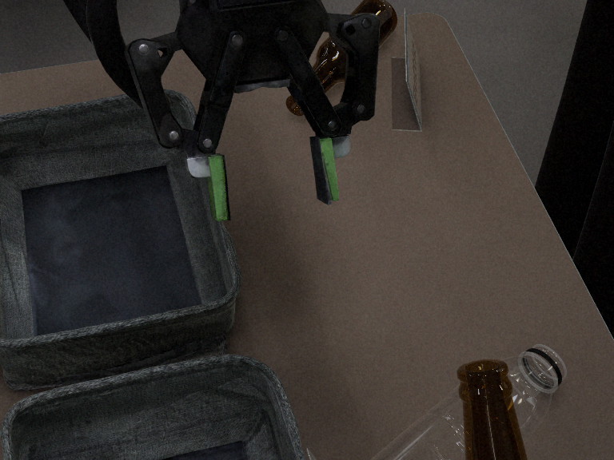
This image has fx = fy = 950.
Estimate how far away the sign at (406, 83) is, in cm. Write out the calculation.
Real size ≈ 14.2 cm
Edge pixels: (405, 8), (407, 130)
Apparent size = sqrt((407 - 405)^2 + (130 - 8)^2) = 122 px
Depth = focal length * real size / apparent size = 950 * 14.2 / 122 = 110.6 cm
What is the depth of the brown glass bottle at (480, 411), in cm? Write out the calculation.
Real size ≈ 2.6 cm
Edge pixels: (462, 413), (515, 408)
Apparent size = sqrt((515 - 462)^2 + (413 - 408)^2) = 53 px
Depth = focal length * real size / apparent size = 950 * 2.6 / 53 = 46.6 cm
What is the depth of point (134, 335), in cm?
83.0
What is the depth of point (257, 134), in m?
1.066
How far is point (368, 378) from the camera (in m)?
0.878
